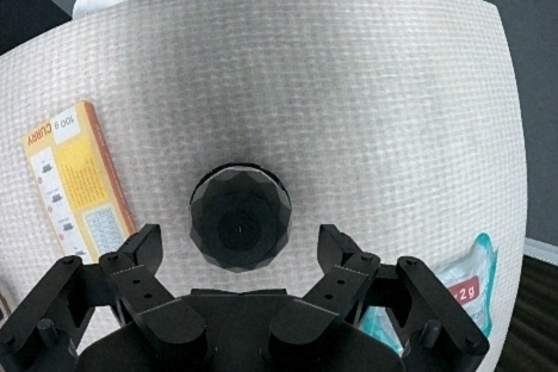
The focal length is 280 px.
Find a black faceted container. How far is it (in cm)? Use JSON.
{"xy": [224, 230], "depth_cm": 16.4}
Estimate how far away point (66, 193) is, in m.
0.212
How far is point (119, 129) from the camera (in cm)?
22.7
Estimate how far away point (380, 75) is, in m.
0.229
